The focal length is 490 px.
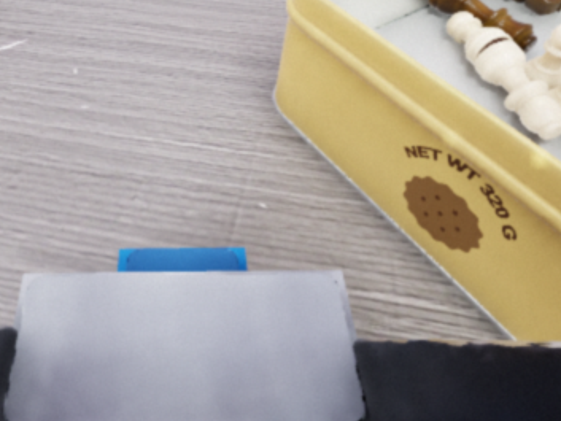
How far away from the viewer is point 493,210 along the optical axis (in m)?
0.15

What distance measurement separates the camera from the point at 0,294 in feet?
0.48

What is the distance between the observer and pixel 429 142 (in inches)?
6.02

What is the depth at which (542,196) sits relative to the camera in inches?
5.31

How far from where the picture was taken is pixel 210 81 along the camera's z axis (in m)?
0.21

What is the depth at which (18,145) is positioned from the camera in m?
0.18

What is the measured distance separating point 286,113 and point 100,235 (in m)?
0.09

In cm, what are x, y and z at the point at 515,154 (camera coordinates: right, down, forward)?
(5.5, -1.4, 13.5)

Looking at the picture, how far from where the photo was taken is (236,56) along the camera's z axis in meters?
0.23

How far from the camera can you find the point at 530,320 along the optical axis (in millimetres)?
158

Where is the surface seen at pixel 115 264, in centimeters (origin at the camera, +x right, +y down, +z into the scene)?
(-5.6, 1.8, 15.8)

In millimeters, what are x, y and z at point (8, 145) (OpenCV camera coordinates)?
(-109, -26, 178)

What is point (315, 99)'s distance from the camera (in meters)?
0.18
